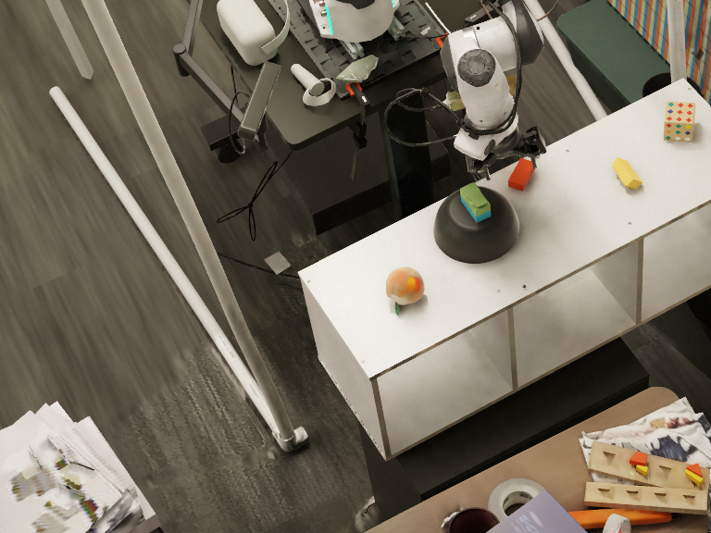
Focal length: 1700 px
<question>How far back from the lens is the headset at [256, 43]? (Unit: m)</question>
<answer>3.63 m</answer>
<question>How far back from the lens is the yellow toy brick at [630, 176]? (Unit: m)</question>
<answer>3.36 m</answer>
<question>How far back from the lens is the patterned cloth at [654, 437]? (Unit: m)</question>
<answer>3.13 m</answer>
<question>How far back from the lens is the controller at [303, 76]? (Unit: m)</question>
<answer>3.62 m</answer>
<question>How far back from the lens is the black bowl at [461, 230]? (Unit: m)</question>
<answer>3.30 m</answer>
